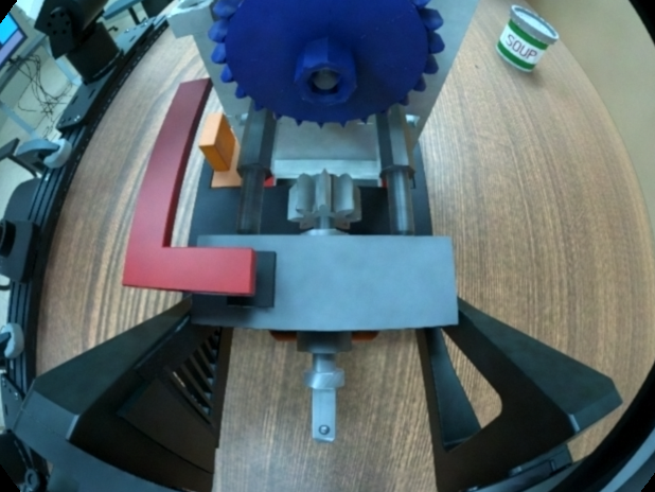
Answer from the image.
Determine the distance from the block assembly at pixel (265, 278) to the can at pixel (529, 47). 404 mm.
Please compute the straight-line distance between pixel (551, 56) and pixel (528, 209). 372 mm.
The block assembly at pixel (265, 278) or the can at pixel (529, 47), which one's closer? The block assembly.
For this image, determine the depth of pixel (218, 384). 78 mm.
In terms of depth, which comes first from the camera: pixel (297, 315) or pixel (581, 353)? Pixel (297, 315).
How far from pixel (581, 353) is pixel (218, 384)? 282 mm.
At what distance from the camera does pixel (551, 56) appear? 276 mm.
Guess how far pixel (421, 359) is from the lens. 89 mm.
